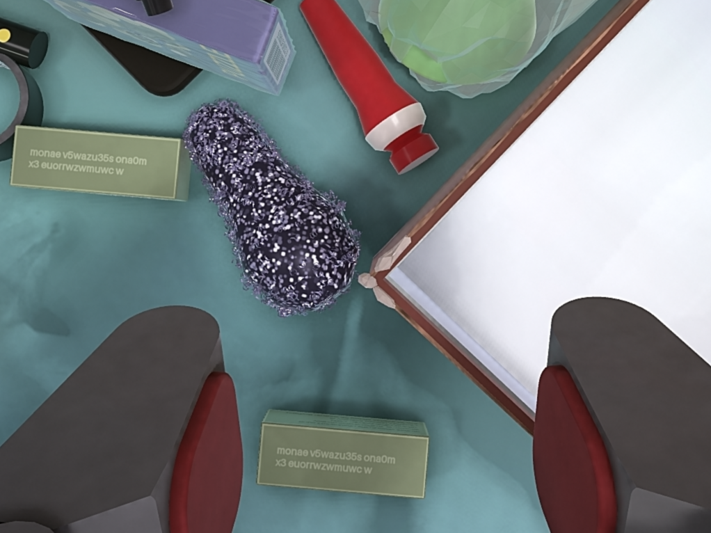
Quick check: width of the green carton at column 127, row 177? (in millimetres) Approx. 21 mm.
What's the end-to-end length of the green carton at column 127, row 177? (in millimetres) Approx. 60 mm.
